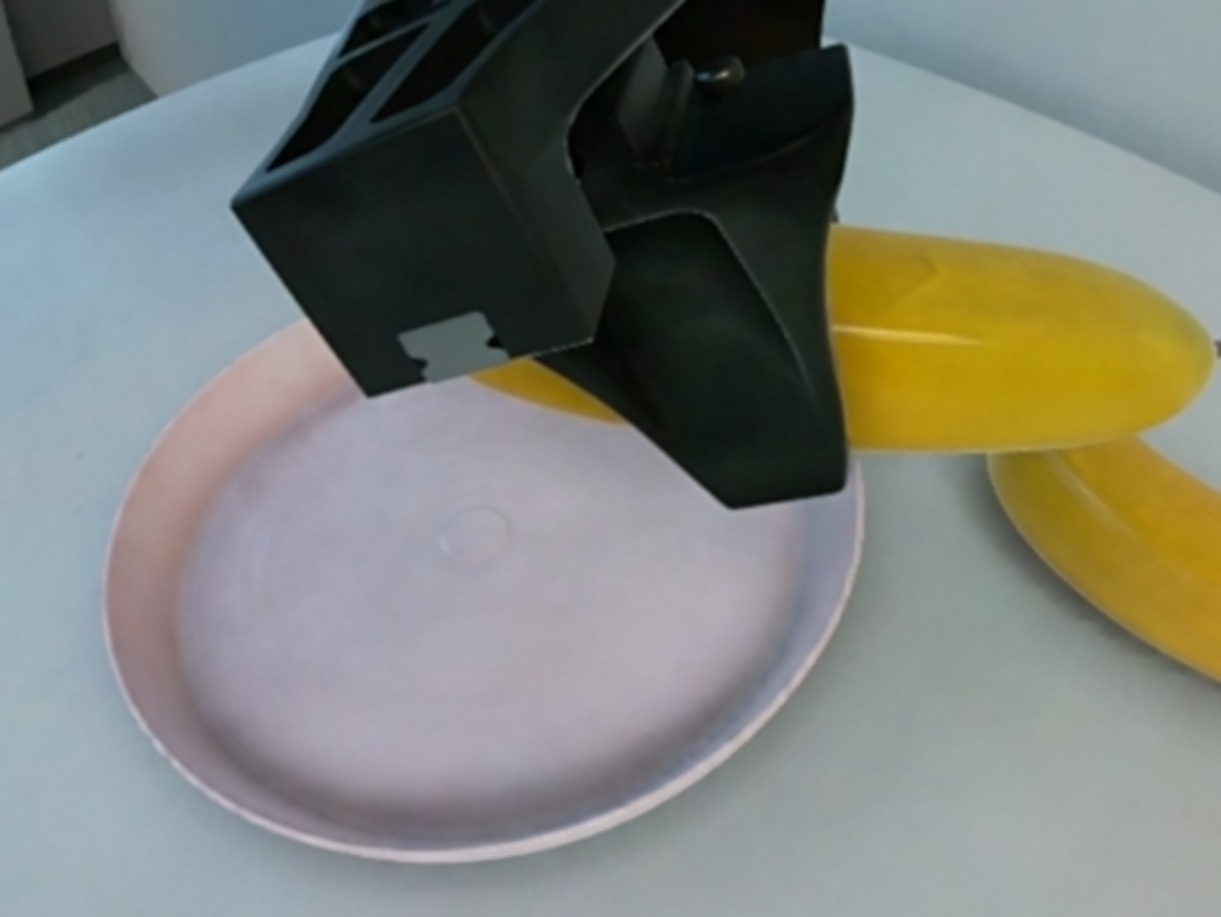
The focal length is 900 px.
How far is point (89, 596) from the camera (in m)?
0.20
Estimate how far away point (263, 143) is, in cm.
40.3
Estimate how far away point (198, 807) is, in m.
0.16
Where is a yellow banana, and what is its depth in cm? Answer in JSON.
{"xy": [1035, 380], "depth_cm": 13.4}
